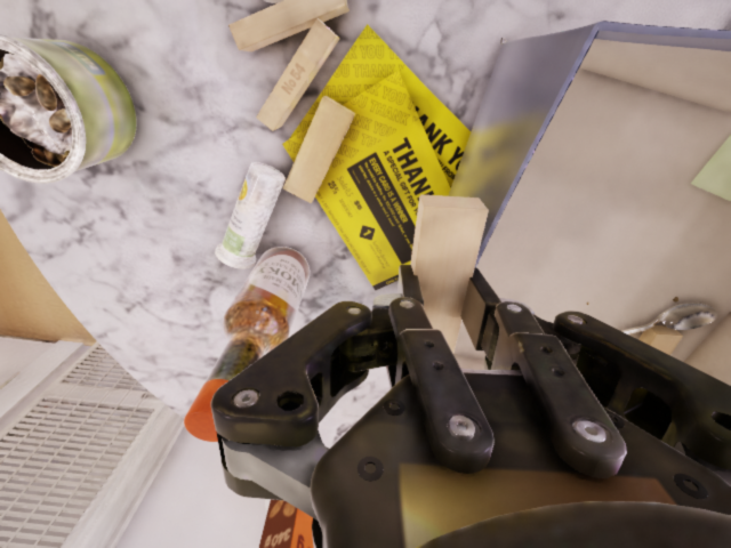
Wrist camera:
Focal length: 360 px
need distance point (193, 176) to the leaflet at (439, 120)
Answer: Approximately 208 millimetres
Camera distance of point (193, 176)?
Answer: Approximately 305 millimetres
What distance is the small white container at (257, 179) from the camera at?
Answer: Approximately 274 millimetres
